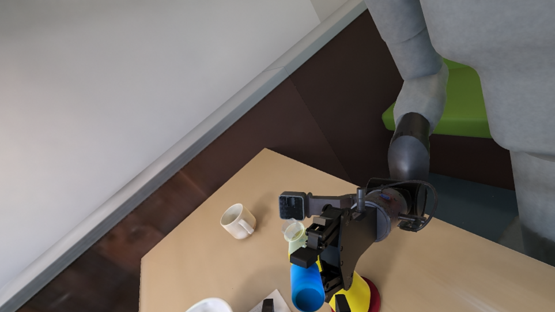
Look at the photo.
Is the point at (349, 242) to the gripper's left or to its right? right
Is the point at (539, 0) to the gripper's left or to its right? right
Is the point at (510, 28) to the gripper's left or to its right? right
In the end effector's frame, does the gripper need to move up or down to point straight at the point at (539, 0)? up
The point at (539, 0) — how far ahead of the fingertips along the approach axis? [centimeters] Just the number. 7.2
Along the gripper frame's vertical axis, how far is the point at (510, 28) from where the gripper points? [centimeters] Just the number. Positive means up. 22.4
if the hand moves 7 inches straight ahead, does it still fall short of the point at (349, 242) No.
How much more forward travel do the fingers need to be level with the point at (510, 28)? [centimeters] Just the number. 9.7
